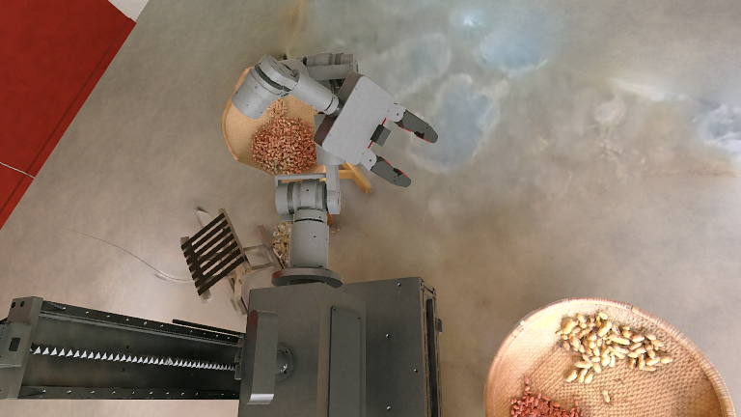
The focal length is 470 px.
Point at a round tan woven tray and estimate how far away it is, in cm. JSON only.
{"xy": [684, 383], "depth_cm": 107.3}
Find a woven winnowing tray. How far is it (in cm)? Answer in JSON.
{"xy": [239, 129], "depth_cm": 191.2}
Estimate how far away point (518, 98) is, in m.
1.884
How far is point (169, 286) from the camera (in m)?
2.245
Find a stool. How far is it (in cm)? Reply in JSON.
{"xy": [242, 261], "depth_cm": 176.0}
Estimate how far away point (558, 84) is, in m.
1.840
